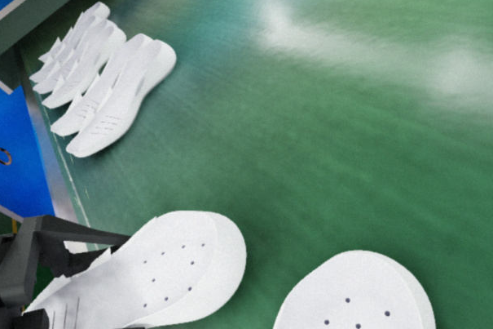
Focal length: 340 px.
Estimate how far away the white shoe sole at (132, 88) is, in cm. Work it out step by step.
True size ≈ 23.3 cm
Edge pixels: (79, 157), (166, 44)
Size in pixels = √((166 - 79)² + (157 - 44)²) = 143 px
Distance from the camera = focal length × true size / size in pixels = 340 × 23.3 / 143 = 55.4 cm
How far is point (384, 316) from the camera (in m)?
0.206
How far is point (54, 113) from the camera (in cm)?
72.4
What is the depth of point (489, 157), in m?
0.249
